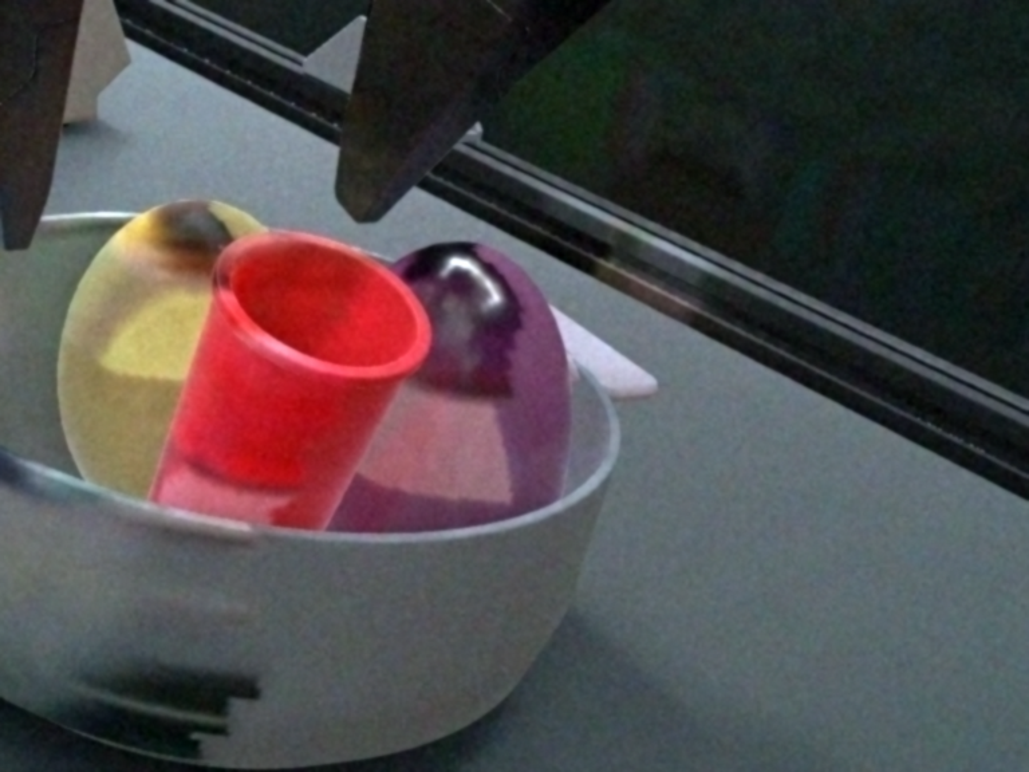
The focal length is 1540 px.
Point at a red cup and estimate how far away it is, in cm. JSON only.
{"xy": [291, 388], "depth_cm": 18.7}
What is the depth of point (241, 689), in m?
0.206
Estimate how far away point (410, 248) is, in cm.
47.6
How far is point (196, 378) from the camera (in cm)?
19.6
